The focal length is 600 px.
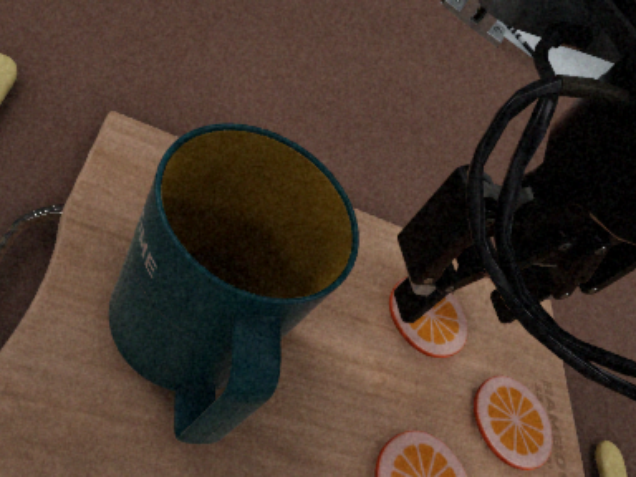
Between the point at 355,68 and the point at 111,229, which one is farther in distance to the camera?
the point at 355,68

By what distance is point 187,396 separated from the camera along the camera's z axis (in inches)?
10.18

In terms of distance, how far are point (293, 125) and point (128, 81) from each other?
0.119 meters

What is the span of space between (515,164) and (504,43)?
56.0 cm

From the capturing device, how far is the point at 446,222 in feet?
0.845

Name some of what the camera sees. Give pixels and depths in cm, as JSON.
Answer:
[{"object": "toy knife", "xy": [607, 457], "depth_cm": 38.7}, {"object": "teal cup", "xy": [274, 252], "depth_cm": 28.7}]

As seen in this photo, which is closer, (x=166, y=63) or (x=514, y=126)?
(x=166, y=63)

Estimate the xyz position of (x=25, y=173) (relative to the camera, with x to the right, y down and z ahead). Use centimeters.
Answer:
(-15.5, -3.5, 31.9)

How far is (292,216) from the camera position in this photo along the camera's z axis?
0.271 m

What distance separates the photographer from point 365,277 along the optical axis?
363 millimetres

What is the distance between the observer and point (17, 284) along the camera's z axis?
0.285 meters

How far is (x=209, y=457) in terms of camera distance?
26.2 centimetres

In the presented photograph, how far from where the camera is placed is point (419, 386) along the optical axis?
1.102 ft

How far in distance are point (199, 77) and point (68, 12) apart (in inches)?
3.64

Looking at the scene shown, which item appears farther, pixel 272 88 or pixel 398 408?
pixel 272 88

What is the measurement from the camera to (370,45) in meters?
0.553

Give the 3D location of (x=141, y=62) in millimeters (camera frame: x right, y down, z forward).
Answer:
(-119, -119, 404)

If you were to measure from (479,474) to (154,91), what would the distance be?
1.006 ft
